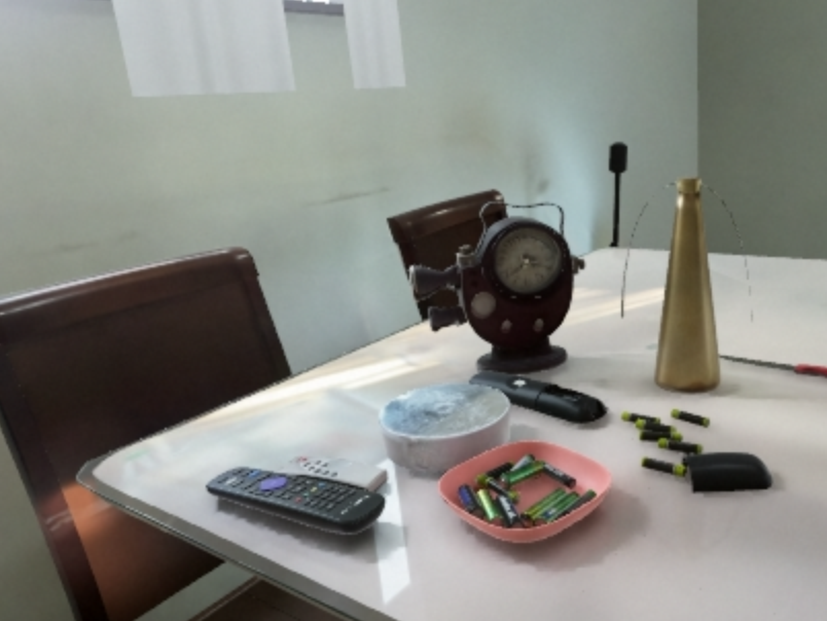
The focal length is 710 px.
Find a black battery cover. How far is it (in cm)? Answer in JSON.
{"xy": [708, 467], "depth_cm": 65.1}
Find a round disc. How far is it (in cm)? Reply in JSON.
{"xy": [426, 422], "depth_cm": 73.6}
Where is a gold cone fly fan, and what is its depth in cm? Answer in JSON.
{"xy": [690, 350], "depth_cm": 84.3}
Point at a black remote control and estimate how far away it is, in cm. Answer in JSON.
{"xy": [556, 399], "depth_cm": 81.7}
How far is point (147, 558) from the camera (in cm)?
99.3
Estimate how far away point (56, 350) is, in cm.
94.2
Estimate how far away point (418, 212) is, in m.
1.462
